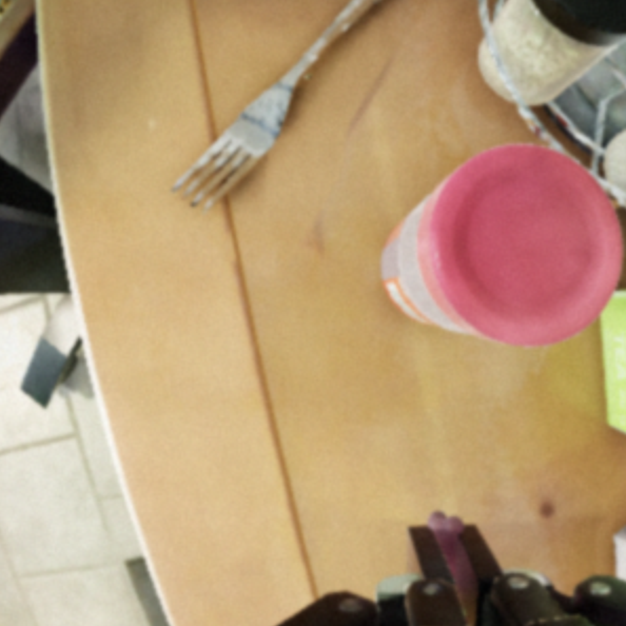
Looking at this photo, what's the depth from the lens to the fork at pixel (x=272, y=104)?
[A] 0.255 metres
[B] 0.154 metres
[A] 0.255 metres
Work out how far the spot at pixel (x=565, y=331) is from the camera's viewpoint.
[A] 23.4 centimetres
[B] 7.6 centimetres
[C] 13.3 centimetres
[C] 13.3 centimetres
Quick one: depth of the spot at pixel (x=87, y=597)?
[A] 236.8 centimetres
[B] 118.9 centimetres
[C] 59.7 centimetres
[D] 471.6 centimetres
[B] 118.9 centimetres
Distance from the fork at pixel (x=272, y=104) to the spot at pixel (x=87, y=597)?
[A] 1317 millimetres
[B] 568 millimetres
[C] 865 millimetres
[A] 1317 millimetres
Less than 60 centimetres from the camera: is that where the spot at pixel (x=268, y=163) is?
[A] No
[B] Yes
[B] Yes
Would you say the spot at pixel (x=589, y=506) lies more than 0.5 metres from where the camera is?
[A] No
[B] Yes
[A] No
